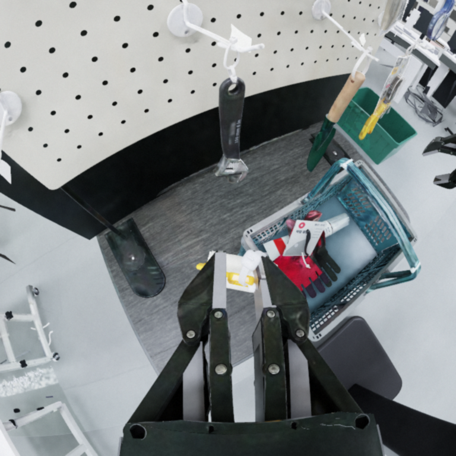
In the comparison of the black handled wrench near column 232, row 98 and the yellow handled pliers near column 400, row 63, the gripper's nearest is the black handled wrench.
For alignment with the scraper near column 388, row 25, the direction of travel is right.
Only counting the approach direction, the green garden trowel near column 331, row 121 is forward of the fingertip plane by 0.224 meters.
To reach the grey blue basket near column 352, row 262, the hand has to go right.
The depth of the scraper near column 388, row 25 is 0.113 meters.
